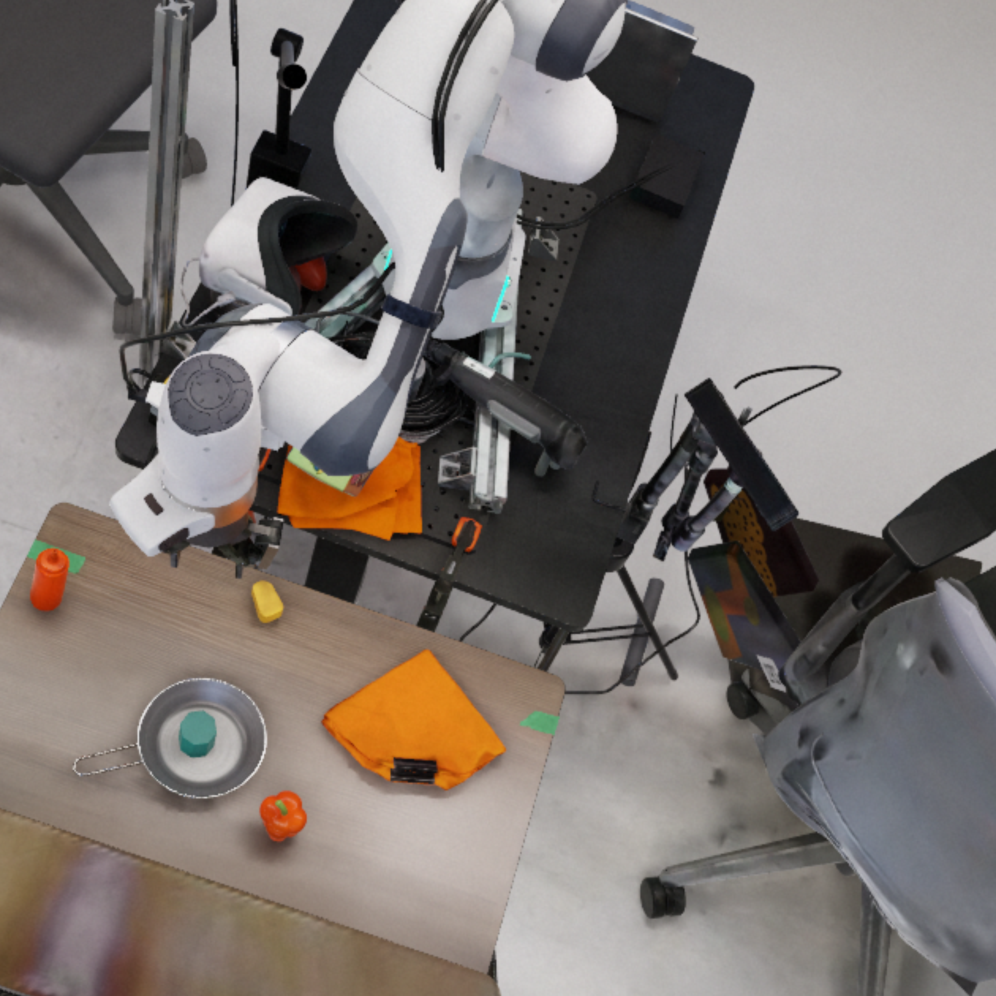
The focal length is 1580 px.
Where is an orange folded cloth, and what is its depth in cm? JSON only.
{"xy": [391, 715], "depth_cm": 175.3}
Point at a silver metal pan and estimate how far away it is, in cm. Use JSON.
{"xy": [158, 748], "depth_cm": 169.3}
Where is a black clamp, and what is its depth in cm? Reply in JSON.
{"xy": [437, 603], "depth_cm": 187.6}
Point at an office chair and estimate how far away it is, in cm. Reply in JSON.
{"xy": [3, 11], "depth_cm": 240.4}
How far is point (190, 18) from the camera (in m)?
1.512
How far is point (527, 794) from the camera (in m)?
1.761
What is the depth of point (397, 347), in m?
1.326
